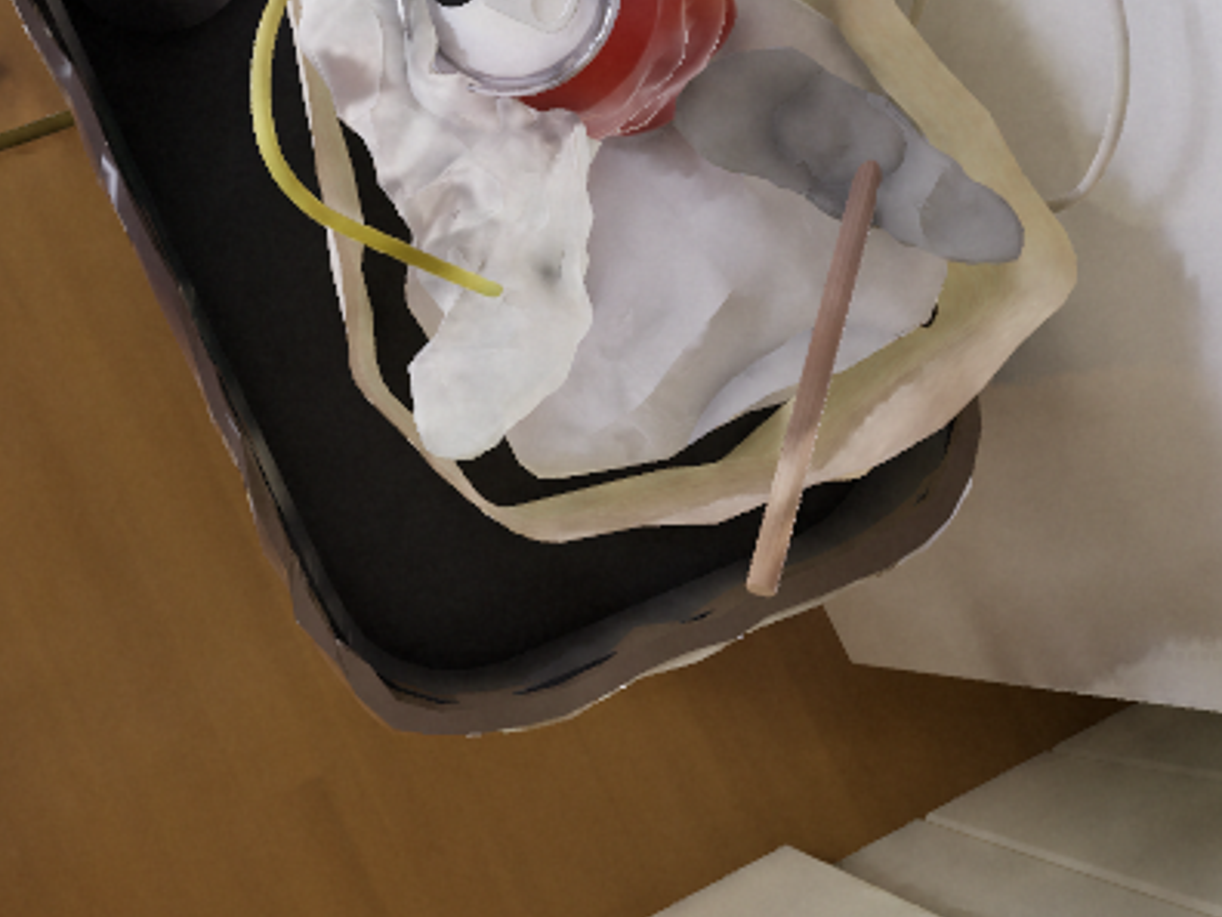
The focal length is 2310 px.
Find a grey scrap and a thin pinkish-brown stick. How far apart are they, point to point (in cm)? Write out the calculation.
Grey scrap: pixel (797, 131), depth ≈ 57.2 cm
Thin pinkish-brown stick: pixel (825, 362), depth ≈ 55.0 cm
Gap in the image plane ≈ 5.7 cm
Depth gap = 57.2 - 55.0 = 2.2 cm
Total distance = sqrt(gap in the image plane^2 + depth gap^2) = sqrt(5.7^2 + 2.2^2) = 6.1 cm
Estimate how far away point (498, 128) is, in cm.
55.1
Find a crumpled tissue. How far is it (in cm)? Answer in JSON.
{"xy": [495, 344], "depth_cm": 51.0}
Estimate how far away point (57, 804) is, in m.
1.184
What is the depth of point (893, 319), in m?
0.634
